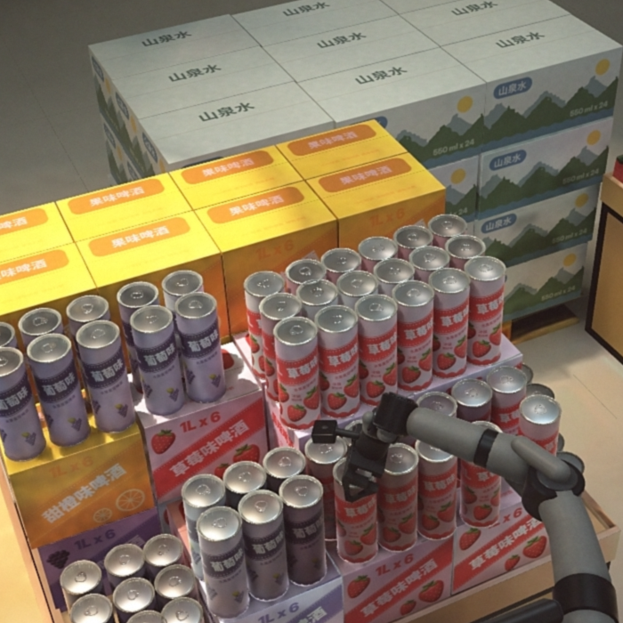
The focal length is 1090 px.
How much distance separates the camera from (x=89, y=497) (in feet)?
7.054

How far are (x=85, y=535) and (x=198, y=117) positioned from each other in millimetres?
1321

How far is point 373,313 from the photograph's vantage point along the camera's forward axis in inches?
79.15

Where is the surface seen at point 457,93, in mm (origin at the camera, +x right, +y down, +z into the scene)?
(422, -629, 3124)

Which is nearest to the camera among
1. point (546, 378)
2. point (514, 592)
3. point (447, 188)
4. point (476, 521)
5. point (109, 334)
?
point (109, 334)

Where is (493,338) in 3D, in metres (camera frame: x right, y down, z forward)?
(0.363, 0.054, 2.166)

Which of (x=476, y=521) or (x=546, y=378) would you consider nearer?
(x=476, y=521)

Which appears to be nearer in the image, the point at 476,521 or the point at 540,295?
the point at 476,521

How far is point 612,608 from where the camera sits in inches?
58.32

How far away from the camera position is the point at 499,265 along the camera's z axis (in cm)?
210.9

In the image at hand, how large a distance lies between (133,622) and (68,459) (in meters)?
0.329

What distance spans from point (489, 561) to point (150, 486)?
0.727m

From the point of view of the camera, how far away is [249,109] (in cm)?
307.5

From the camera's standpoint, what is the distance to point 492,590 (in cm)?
231.6

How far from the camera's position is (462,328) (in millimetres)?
2111

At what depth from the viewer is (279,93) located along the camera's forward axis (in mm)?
3148

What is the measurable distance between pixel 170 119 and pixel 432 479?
4.795 feet

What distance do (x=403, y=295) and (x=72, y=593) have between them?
0.852 meters

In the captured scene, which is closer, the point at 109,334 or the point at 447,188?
the point at 109,334

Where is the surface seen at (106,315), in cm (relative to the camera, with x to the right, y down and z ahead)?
(-38.9, 0.8, 205.3)

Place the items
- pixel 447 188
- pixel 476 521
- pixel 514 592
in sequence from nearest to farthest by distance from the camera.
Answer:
pixel 476 521 → pixel 514 592 → pixel 447 188

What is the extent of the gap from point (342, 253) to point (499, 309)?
1.080ft

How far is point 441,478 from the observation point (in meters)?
2.039
